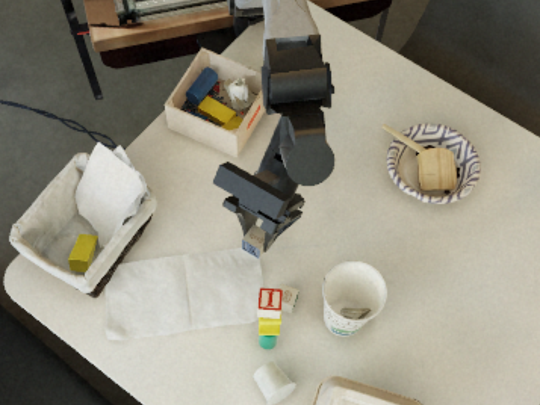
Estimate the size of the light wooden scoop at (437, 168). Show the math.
True size ≈ 6.9 cm
Edges: (437, 148), (437, 190)
Size in the image = 190 − 148 = 42 px
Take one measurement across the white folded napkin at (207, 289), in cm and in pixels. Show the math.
True size ≈ 24.1 cm
Edges: (106, 304), (263, 282)
Size in the image = √((263 − 106)² + (304 − 282)²) = 159 px
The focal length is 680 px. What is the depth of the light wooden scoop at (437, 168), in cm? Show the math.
Distance = focal length × true size / size in the image = 680 × 6.9 / 42 = 111.7 cm
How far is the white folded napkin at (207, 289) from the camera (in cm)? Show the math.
Distance = focal length × true size / size in the image = 680 × 24.1 / 159 = 103.1 cm
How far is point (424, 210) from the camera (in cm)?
109.7
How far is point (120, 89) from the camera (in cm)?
205.2
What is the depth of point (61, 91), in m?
2.043
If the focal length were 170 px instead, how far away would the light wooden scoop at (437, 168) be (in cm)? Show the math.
Distance = focal length × true size / size in the image = 170 × 6.9 / 42 = 27.9 cm
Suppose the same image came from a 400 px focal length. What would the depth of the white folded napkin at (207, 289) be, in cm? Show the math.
Distance = focal length × true size / size in the image = 400 × 24.1 / 159 = 60.6 cm
